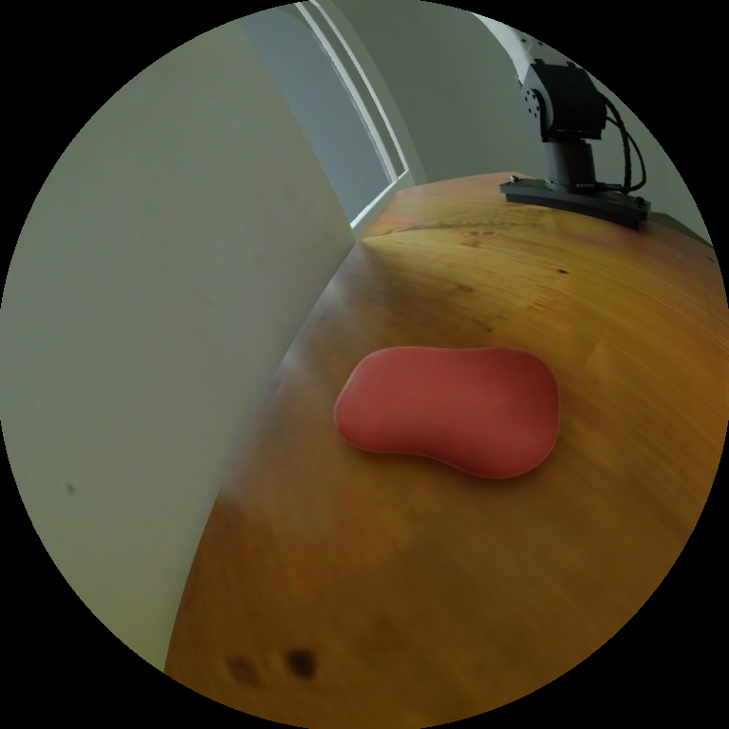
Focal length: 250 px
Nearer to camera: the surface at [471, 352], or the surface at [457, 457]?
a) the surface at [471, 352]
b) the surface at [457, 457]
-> b) the surface at [457, 457]
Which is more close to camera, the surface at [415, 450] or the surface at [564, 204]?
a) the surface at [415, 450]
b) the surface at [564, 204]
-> a) the surface at [415, 450]
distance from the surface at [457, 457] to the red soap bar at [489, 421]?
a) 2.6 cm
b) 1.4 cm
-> b) 1.4 cm
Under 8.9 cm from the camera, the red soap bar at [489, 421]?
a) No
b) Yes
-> b) Yes
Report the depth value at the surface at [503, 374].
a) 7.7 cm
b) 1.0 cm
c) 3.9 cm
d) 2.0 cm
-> a) 7.7 cm
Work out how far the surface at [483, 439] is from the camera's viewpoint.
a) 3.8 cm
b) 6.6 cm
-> b) 6.6 cm
